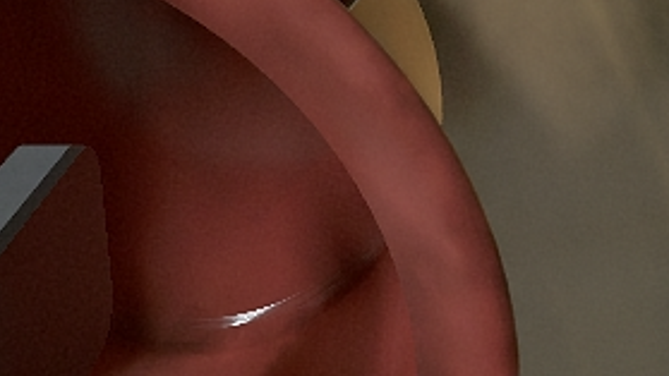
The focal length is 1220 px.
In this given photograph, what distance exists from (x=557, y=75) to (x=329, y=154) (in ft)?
0.113

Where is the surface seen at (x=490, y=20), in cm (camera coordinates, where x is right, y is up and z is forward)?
(2.2, 2.3, 16.7)

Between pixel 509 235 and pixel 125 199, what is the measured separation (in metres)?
0.057

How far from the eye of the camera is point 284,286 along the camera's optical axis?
0.604 ft

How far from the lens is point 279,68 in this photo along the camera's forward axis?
90 mm

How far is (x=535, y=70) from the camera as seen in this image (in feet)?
0.556

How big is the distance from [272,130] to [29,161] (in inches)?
2.33

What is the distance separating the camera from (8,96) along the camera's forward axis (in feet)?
0.580

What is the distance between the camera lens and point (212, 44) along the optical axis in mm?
171

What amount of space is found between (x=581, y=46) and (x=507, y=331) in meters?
0.082

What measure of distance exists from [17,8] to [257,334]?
0.058 meters

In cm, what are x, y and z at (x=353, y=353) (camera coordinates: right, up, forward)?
(0.3, -2.1, 15.7)

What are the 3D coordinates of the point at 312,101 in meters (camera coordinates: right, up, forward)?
(-0.002, 0.006, 0.091)

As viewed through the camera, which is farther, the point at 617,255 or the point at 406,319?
the point at 617,255

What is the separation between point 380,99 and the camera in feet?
0.287

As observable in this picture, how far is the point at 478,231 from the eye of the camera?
3.58 inches

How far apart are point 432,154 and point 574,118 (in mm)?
87

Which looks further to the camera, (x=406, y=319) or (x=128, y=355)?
(x=128, y=355)

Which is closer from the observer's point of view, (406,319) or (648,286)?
(406,319)

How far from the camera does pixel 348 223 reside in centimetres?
17.9

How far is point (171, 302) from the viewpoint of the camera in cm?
18.7
